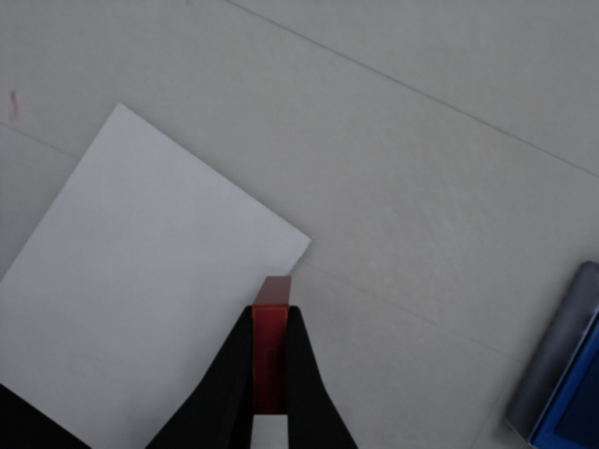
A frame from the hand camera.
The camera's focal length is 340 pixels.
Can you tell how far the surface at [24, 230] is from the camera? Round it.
Roughly 16cm from the viewpoint.
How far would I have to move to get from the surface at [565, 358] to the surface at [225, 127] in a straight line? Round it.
Roughly 18cm.
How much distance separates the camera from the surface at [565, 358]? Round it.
Somewhere near 14cm.
